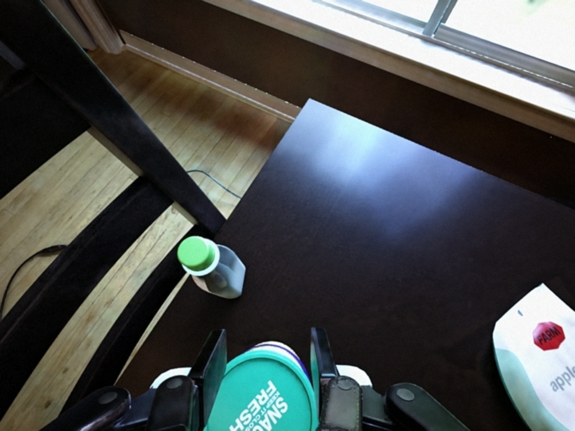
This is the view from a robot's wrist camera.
**How far forward must the end effector still travel before its fingertips come level with the green-capped bottle located at (195, 253)?**
About 2.8 inches.

**How much do the fingers need to go left or right to get in line with the chair located at (42, 109)?**
Should be 6.6 inches left.

**For alignment with the surface at (23, 59), is a left correction of the hand required?**
yes

**I need to point straight at the green-capped bottle located at (195, 253). How much left/right, how much up/down?**
Correction is 2.4 inches left and 1.3 inches up.

**In the tool frame, what is the left/right and up/down move toward the surface at (491, 215)?**
I'd say 12.4 inches right and 1.9 inches up.

**remaining TCP advance to the chair located at (42, 109)?**
Roughly 2.5 inches ahead of the tips.

